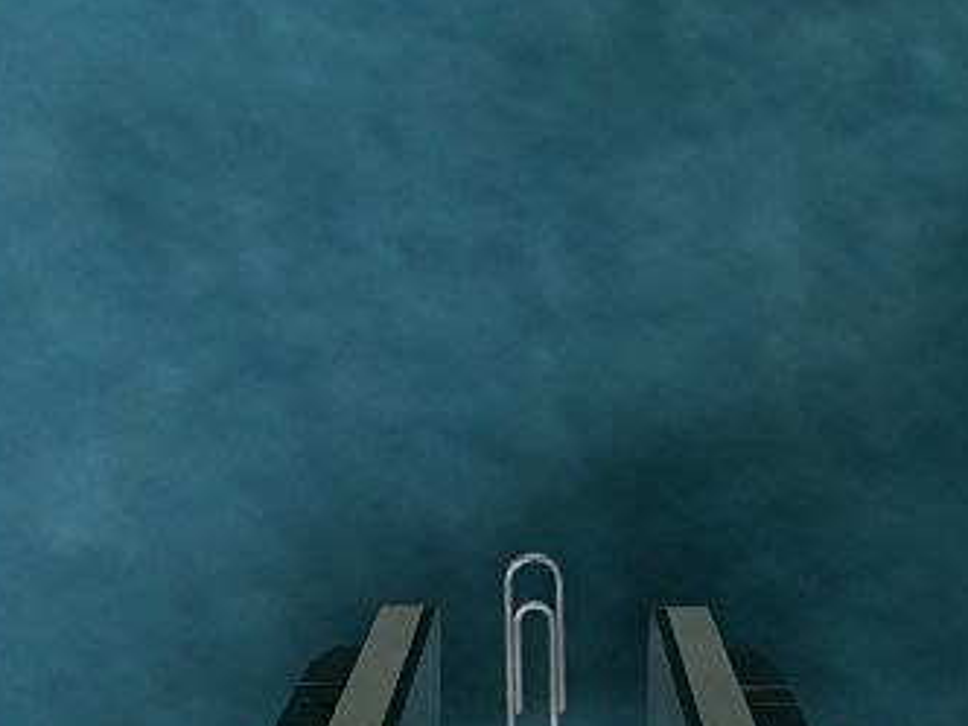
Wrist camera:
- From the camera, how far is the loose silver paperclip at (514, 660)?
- About 6.2 inches.
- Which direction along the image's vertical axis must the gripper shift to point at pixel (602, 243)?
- Up.
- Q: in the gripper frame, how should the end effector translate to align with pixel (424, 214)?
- Left: 0.6 inches, up: 2.3 inches.
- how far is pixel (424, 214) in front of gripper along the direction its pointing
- About 0.6 inches.
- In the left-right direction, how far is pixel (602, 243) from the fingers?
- Right: 0.3 inches.
